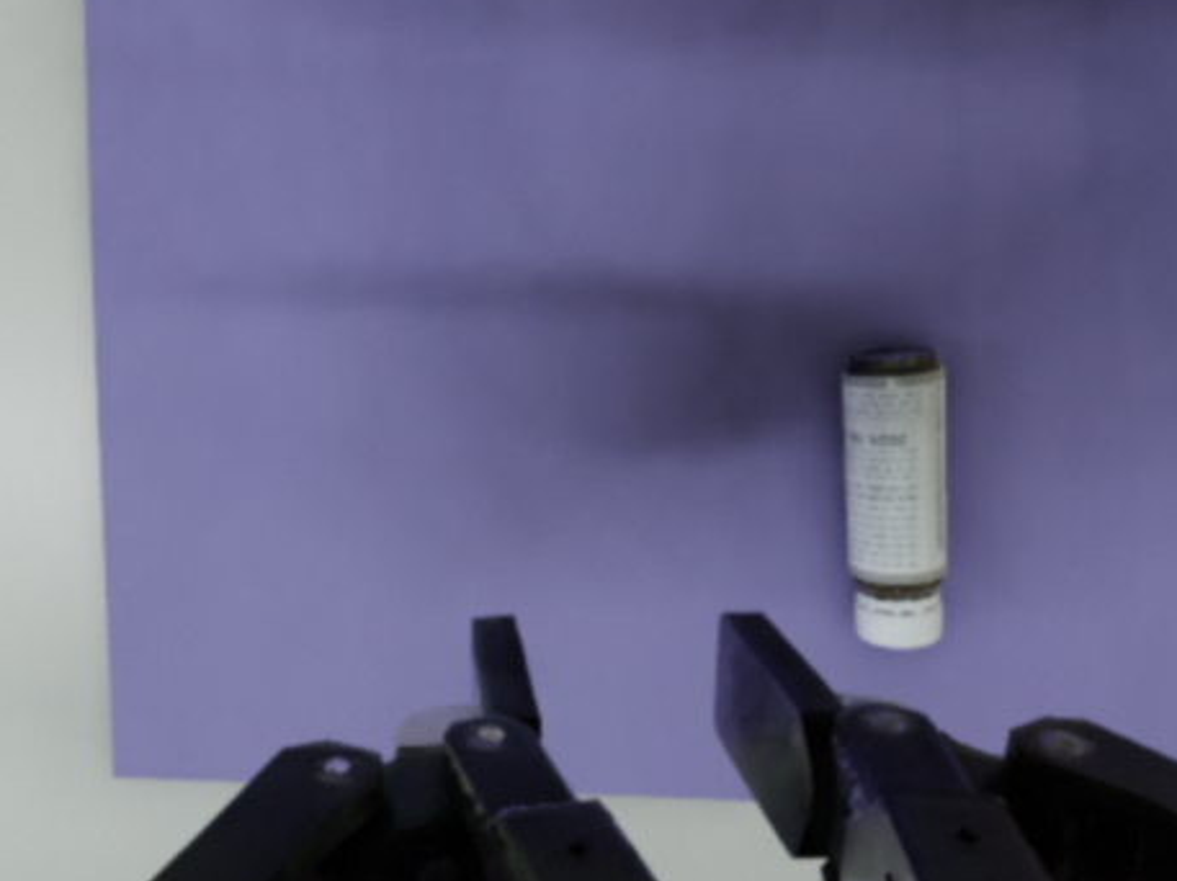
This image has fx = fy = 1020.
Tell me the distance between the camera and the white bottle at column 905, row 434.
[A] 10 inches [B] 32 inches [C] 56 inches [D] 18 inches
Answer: A
